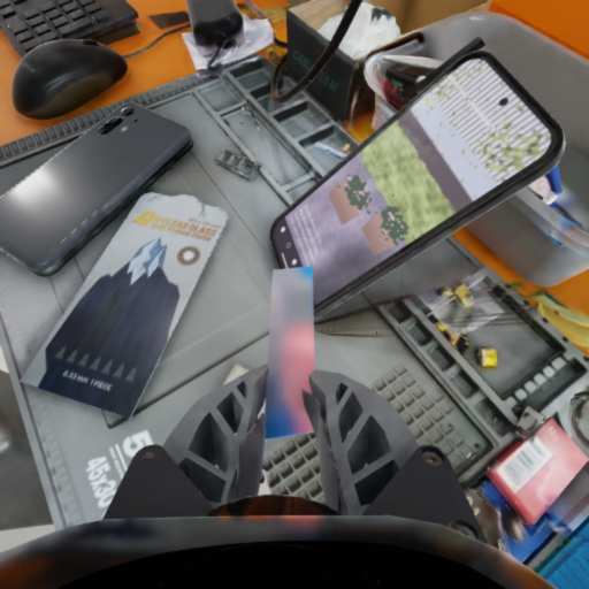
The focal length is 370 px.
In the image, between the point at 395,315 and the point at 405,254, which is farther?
the point at 395,315

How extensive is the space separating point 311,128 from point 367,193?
147 mm

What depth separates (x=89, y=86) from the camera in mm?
346

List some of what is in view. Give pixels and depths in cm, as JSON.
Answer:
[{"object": "small elongated container", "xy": [295, 352], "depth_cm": 15.0}, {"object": "black computer mouse", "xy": [56, 70], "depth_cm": 32.7}, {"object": "phone", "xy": [369, 193], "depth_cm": 21.6}, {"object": "dark grey rounded slab", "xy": [74, 207], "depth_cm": 26.9}, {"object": "screen protector package", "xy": [178, 246], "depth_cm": 26.7}, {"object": "red small box", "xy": [541, 479], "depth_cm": 18.9}]

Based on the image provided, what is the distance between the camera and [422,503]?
7.8 centimetres

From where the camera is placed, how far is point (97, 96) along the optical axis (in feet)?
1.17

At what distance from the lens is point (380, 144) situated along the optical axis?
0.22 m

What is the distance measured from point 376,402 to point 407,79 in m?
0.23

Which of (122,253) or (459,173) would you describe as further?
(122,253)

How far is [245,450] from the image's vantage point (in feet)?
0.32

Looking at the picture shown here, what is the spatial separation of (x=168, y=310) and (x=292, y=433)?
13.9 centimetres

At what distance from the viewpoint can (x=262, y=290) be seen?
25.4cm

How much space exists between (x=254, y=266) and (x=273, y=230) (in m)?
0.03

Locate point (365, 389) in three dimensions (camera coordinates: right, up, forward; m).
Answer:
(0.024, -0.033, 0.128)

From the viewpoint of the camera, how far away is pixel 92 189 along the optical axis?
27.7 centimetres

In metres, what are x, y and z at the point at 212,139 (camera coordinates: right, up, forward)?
(-0.072, 0.136, 0.325)

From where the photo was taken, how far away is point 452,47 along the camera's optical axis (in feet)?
1.01

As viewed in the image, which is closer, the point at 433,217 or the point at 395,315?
the point at 433,217
